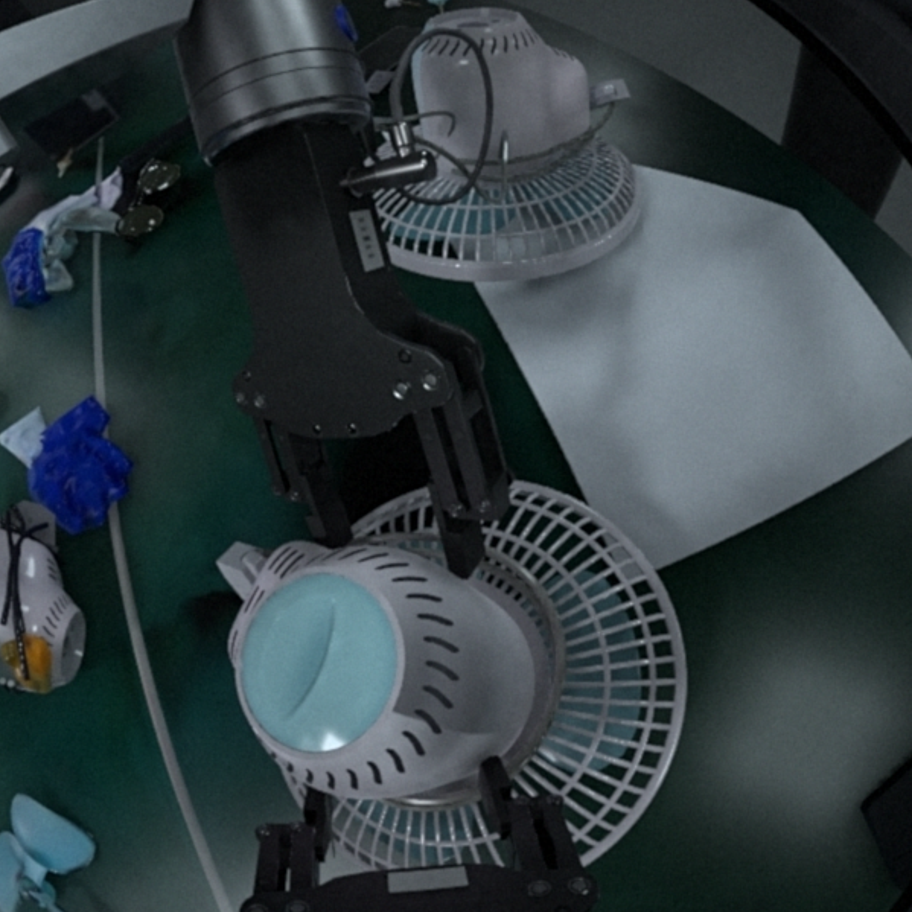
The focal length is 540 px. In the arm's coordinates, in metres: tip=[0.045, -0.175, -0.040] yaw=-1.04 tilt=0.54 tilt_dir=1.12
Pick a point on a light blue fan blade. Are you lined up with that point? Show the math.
Light blue fan blade: pixel (58, 842)
Spot straight below the gripper: (435, 761)
Offset right in the image ≈ -0.325 m
Offset up in the image ≈ -0.112 m
Image right, in the arm's axes = (cos(yaw), sin(yaw)) = (cos(-1.04), sin(-1.04)) = (0.506, -0.862)
Image up, in the arm's axes = (-sin(yaw), cos(yaw)) = (0.862, 0.506)
Move = offset right · image right + offset up · image up = -0.325 · (0.506, -0.862) + (-0.112) · (0.862, 0.506) = (-0.261, 0.223) m
Target = tip + move = (0.045, -0.175) + (-0.261, 0.223) = (-0.216, 0.048) m
Distance to move = √((-0.261)² + 0.223²) = 0.343 m
Lined up (within 0.02 m)? 0.343 ≥ 0.02, so no
